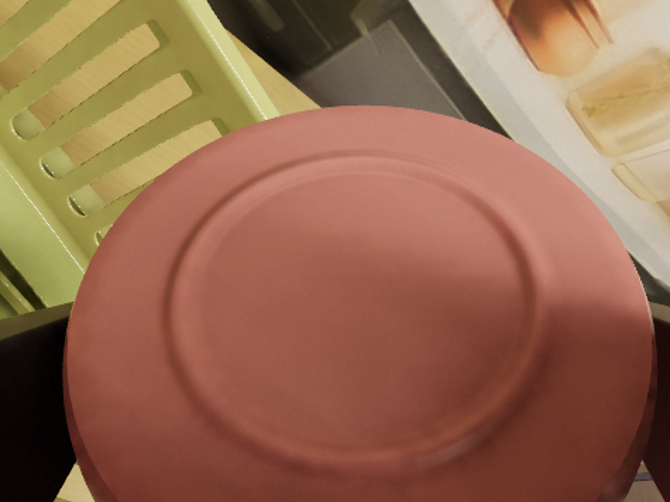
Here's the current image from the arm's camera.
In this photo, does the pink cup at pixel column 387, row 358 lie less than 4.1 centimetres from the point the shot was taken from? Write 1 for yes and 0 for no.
0
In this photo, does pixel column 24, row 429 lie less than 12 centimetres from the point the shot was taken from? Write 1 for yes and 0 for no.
1
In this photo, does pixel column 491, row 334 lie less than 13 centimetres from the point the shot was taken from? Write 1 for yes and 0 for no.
1
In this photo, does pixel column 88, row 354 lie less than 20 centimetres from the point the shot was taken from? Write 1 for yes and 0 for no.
1
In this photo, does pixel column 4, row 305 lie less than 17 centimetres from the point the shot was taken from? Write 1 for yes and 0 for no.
0
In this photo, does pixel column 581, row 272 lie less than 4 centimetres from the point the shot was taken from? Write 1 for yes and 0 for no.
0
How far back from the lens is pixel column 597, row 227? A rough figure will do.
8 centimetres
